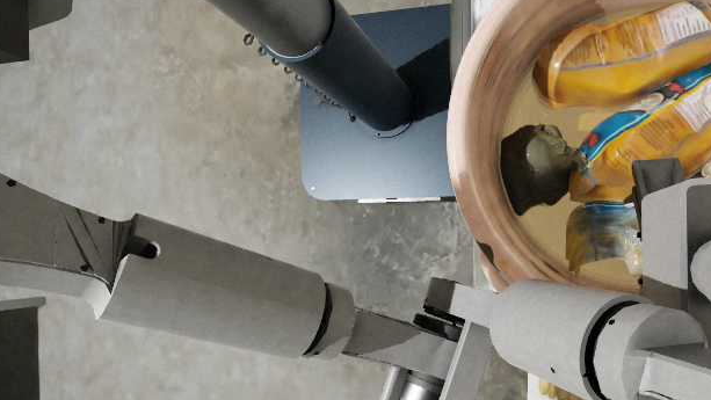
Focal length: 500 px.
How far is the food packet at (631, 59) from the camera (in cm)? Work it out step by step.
Real size ≈ 8.7 cm
Edges: (621, 18), (641, 96)
Size in pixels = sqrt((641 - 621)^2 + (96 - 18)^2) = 81 px
Distance from the camera = focal length * real size / size in pixels = 500 * 8.7 / 81 = 53.7 cm
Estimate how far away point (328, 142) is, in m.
1.46
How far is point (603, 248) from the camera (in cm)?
53.6
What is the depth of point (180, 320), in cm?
26.5
